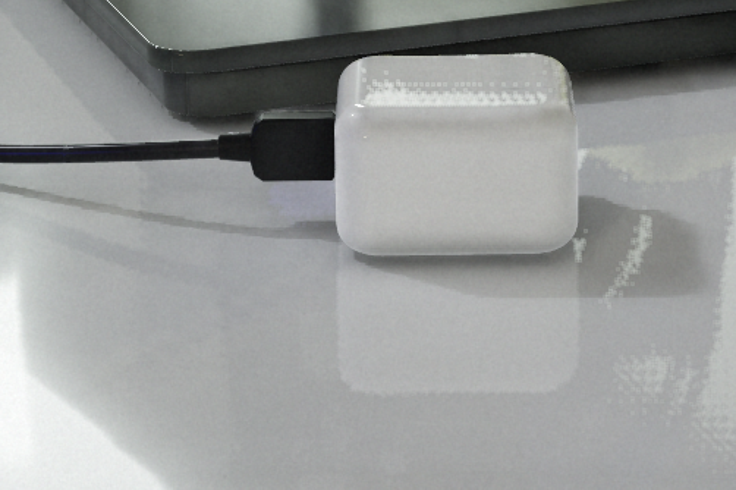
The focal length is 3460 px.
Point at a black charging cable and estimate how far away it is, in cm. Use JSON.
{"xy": [179, 147], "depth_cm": 66.6}
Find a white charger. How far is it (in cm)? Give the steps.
Position in the image: (402, 182)
Edges: (334, 157), (577, 152)
Apparent size = √((577 − 334)² + (157 − 152)²) = 243 px
True size ≈ 4.5 cm
Depth = focal length × true size / apparent size = 3460 × 4.5 / 243 = 64.1 cm
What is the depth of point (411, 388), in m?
0.580
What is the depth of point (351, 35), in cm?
73.5
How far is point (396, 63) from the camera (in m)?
0.667
